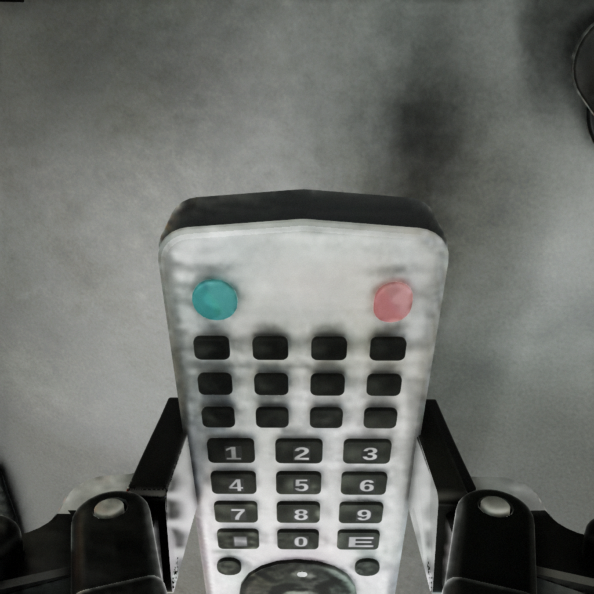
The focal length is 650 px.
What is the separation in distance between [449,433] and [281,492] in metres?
0.037

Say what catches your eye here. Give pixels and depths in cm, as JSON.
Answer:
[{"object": "remote control", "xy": [283, 322], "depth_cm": 11.2}]

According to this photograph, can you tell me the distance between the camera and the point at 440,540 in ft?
0.369

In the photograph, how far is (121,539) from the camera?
0.095 metres

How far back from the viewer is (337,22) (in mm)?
216

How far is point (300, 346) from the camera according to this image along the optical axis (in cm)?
11.5

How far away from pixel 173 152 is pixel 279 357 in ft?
0.507

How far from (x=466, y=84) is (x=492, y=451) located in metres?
0.148

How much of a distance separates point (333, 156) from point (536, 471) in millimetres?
155

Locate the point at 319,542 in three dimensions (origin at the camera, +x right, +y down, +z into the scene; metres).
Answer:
(0.005, 0.056, 0.149)

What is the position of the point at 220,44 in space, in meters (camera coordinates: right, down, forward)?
(-0.027, -0.088, 0.228)

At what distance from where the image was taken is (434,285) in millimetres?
108

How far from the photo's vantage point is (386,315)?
110 mm

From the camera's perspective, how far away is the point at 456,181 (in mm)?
229

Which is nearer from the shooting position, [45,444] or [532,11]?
[532,11]

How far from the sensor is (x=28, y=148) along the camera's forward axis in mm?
261

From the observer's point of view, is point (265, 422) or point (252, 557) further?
point (252, 557)

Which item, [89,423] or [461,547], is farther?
[89,423]
